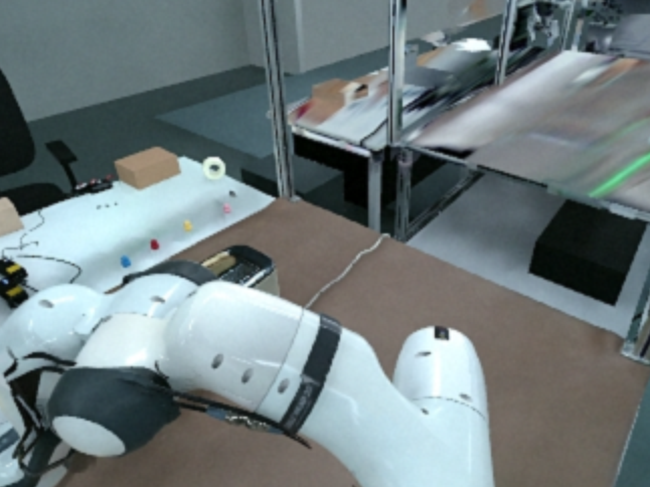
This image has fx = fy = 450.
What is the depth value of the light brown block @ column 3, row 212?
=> 1.54m
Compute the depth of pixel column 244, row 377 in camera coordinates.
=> 0.44m
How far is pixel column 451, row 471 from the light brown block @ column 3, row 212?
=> 1.62m
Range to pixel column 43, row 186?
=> 2.42m
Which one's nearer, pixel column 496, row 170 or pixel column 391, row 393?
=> Pixel column 391, row 393
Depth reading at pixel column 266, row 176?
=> 2.08m
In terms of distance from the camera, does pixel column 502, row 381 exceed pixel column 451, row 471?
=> Yes
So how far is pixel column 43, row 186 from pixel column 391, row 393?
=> 2.50m
